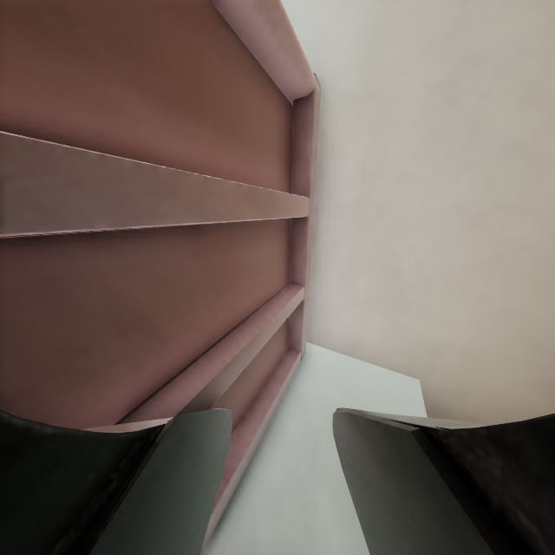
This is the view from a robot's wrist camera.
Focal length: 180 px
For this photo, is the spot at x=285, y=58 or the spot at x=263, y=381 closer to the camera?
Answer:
the spot at x=285, y=58
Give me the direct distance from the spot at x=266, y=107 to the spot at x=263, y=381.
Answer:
19.8cm
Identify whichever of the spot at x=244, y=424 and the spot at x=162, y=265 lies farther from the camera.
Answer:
the spot at x=244, y=424
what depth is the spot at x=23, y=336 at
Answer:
4.1cm
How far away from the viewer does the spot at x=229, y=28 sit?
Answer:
7.7cm
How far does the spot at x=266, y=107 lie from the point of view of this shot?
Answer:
10.8cm
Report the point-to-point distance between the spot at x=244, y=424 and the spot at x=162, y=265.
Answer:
12.7cm
